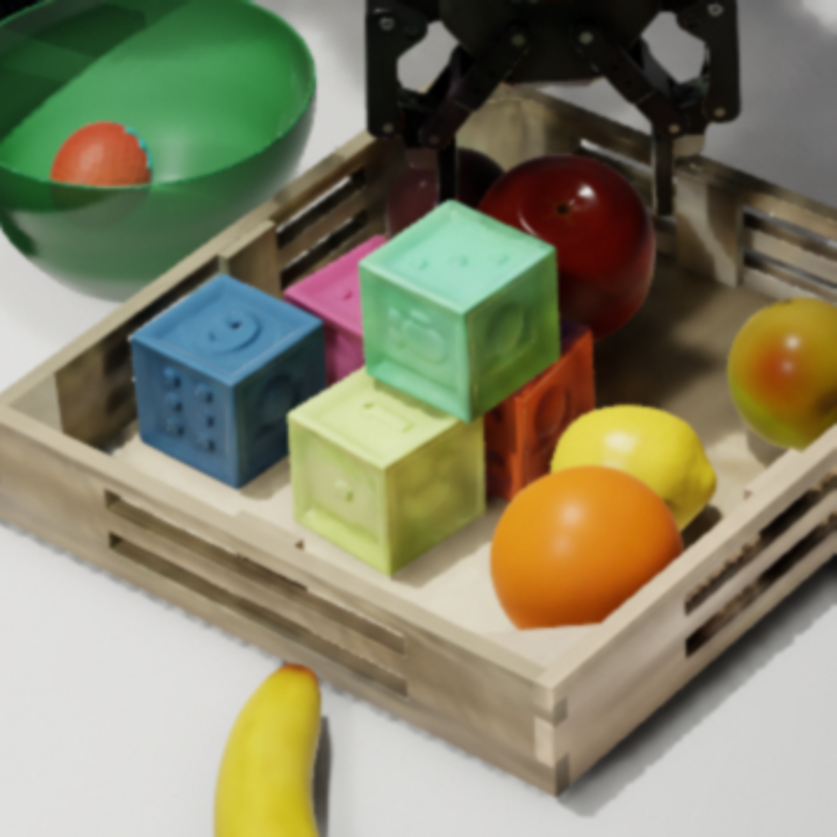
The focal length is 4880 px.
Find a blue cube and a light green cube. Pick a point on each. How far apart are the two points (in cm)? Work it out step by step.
Blue cube: pixel (226, 349), depth ≈ 190.0 cm
Light green cube: pixel (347, 440), depth ≈ 184.4 cm
Gap across the image ≈ 5.6 cm
Depth gap = 190.0 - 184.4 = 5.6 cm
Distance = √(gap across the image² + depth gap²) = √(5.6² + 5.6²) = 7.9 cm
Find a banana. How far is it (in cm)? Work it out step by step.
Location: (256, 793)
Opposite edges: (223, 749), (316, 751)
Span in pixels = √((316 - 223)² + (751 - 749)²) = 93 px
True span ≈ 3.3 cm
Distance from the camera = focal length × true span / span in pixels = 4880 × 3.3 / 93 = 173.2 cm
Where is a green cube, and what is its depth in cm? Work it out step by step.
Location: (477, 340)
Opposite edges: (416, 399), (501, 221)
Span in pixels = √((501 - 416)² + (399 - 221)²) = 197 px
True span ≈ 7.5 cm
Distance from the camera = focal length × true span / span in pixels = 4880 × 7.5 / 197 = 185.8 cm
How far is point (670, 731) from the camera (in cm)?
178.3
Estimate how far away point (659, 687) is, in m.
1.785
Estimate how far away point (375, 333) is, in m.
1.859
